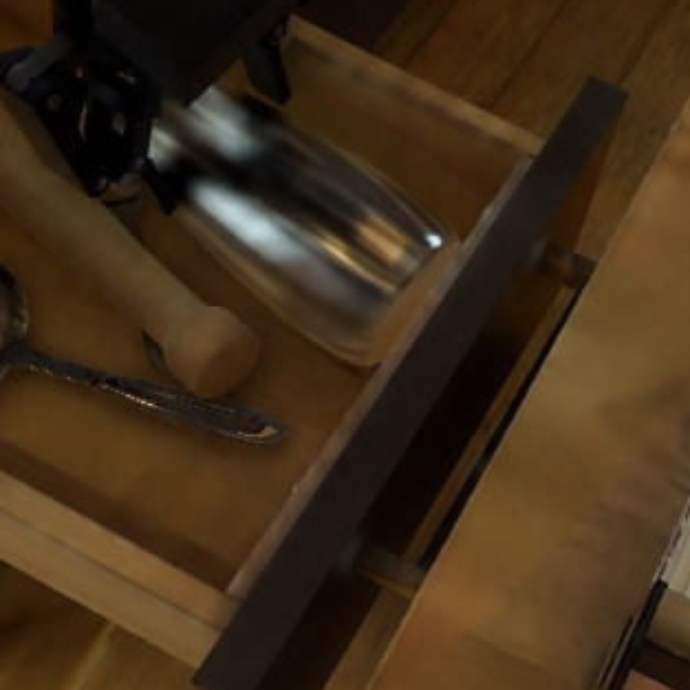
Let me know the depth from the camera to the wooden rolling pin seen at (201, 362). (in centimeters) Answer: 46.3 cm.
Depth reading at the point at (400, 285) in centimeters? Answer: 44.3 cm.
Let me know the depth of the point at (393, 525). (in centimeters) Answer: 42.1 cm.
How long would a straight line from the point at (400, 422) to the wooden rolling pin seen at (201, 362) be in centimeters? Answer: 12.8 cm.
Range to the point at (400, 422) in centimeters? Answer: 36.7 cm.
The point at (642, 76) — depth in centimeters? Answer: 146.1 cm.
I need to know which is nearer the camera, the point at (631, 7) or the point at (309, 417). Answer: The point at (309, 417).
